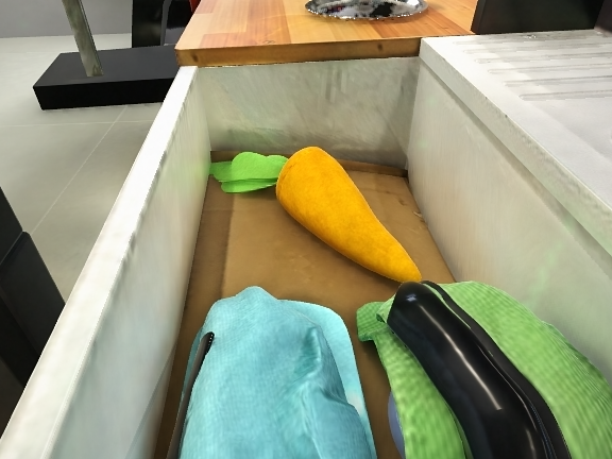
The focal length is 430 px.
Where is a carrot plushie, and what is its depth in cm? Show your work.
Location: (341, 217)
Edges: (310, 231), (344, 169)
Apparent size = √((344 − 310)² + (231 − 169)²) = 71 px
Actual size ≈ 4.1 cm
Depth = focal length × actual size ÷ apparent size = 430 × 4.1 ÷ 71 = 24.8 cm
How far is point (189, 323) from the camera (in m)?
0.201
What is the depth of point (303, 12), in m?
0.352
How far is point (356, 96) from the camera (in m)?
0.302
